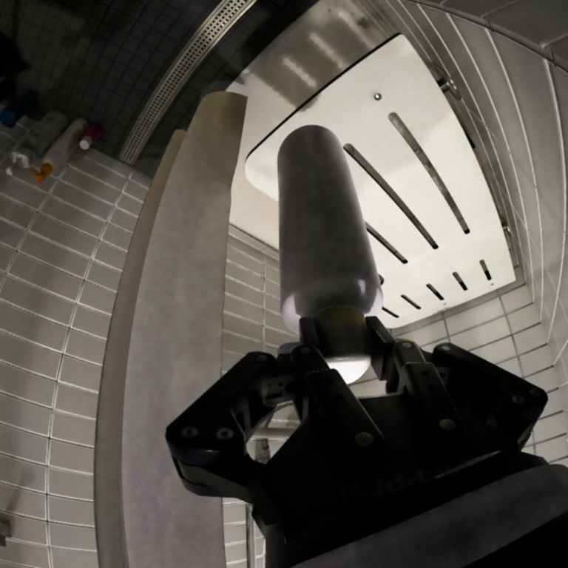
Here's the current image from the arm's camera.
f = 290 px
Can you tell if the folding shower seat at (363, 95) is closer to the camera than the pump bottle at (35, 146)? yes
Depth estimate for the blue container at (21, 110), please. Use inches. approximately 21.7 inches
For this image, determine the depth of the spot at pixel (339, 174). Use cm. approximately 20.4 centimetres
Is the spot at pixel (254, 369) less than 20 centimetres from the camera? yes
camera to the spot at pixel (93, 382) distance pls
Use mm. approximately 619 millimetres
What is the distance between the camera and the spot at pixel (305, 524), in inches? approximately 1.8 inches
